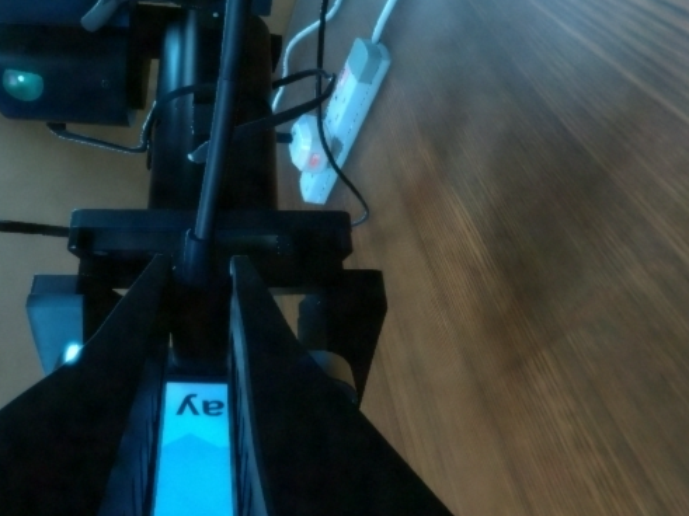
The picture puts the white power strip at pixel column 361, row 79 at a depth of 42.8 cm.
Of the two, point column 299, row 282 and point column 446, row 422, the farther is point column 446, row 422.
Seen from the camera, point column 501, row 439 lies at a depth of 30.4 cm.
